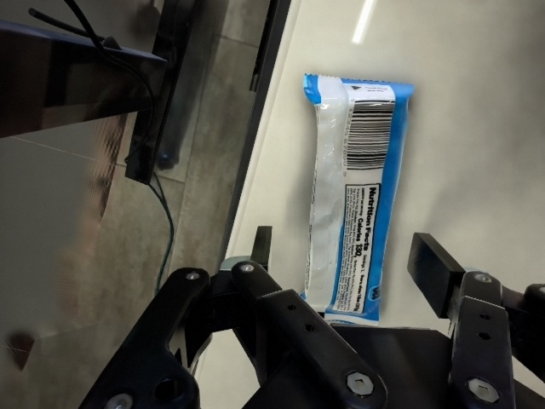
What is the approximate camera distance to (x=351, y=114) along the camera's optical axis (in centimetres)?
14.0

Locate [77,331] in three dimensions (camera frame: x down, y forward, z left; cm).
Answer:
(51.7, 132.5, 79.9)

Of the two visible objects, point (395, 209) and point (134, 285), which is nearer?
point (395, 209)

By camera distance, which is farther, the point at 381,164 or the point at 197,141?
the point at 197,141

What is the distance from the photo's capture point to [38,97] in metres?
0.43

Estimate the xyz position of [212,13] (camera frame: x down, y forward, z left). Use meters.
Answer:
(-0.533, 0.904, 0.167)

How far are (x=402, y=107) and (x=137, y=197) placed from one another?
109.8 cm

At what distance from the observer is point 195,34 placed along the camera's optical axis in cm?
92.4

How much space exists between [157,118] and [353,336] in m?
0.91

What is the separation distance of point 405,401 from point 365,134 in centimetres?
10.4

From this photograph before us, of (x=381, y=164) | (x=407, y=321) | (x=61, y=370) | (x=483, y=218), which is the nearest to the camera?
(x=381, y=164)

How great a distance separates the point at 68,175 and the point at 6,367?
0.99 metres

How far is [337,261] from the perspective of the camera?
0.16 m

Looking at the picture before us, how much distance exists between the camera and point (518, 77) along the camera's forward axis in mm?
149

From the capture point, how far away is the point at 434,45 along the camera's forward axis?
0.477ft

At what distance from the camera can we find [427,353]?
85mm

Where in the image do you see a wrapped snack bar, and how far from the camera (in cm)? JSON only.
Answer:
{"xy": [343, 156], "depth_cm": 14.6}

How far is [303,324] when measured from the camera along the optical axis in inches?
3.30
